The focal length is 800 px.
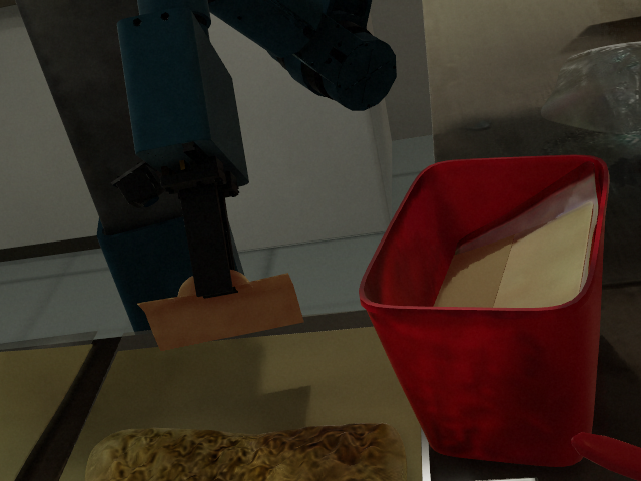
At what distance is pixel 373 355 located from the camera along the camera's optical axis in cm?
55.5

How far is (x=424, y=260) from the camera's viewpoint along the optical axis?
508 mm

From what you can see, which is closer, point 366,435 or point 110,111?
point 366,435

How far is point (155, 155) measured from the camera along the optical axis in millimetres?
482

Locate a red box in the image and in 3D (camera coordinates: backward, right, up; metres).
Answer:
[525,364], at (-0.396, 0.101, -0.061)

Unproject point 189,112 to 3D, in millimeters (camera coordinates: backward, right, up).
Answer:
(-467, -77, 75)

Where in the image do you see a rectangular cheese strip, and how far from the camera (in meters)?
(190, 320), 0.542 meters

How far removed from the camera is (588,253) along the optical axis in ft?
1.423

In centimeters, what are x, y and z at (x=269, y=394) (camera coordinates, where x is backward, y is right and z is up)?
(-54.1, -3.4, -10.4)

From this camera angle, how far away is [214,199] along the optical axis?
1.696ft

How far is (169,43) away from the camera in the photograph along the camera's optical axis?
47.4 centimetres

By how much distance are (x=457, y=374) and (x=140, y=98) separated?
9.47 inches

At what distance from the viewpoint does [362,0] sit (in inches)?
32.31

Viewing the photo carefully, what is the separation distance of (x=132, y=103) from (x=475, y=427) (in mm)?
270

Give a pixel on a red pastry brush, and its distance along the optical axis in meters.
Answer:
(620,461), 0.312 meters

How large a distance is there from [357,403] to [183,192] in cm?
17.6

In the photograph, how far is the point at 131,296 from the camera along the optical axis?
93.0 cm

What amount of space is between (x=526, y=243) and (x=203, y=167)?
205 millimetres

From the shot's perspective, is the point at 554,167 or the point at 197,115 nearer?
the point at 197,115

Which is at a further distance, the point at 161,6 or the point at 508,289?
the point at 161,6
